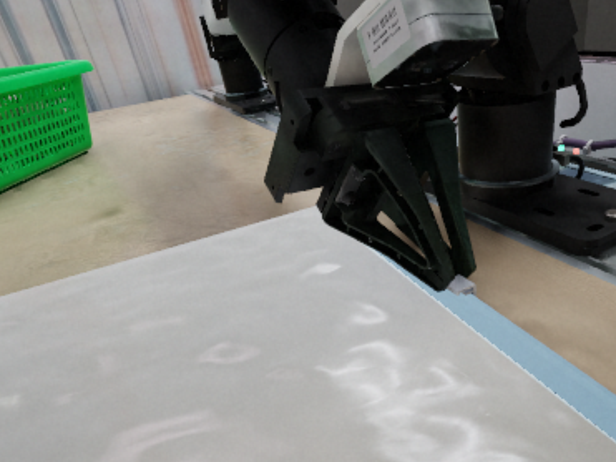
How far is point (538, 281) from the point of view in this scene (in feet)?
0.749

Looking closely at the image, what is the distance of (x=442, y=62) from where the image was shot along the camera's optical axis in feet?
0.659

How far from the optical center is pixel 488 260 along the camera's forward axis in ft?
0.844

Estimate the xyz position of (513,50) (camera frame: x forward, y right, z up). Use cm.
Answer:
(25.6, 11.0, 9.5)

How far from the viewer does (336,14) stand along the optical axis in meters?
0.282

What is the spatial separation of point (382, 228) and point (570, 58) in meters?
0.145

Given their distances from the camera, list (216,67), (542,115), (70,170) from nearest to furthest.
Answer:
(542,115) → (70,170) → (216,67)

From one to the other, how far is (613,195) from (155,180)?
1.356ft

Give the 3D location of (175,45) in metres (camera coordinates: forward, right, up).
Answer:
(1.103, -0.257, 0.368)

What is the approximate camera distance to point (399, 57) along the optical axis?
0.188m

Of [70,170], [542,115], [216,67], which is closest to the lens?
[542,115]

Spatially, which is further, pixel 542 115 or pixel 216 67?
pixel 216 67

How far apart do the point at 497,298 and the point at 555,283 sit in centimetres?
3.2

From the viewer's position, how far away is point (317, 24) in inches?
11.08

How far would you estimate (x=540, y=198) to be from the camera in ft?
0.963

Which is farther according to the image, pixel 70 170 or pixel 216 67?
pixel 216 67

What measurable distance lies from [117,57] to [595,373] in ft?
3.577

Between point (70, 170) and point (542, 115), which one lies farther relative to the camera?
point (70, 170)

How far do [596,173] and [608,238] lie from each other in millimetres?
128

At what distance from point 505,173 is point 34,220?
392 mm

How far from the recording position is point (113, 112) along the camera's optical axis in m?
0.998

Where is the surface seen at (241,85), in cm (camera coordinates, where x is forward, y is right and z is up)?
(82.7, -9.6, 22.3)

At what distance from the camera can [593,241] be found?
9.29 inches
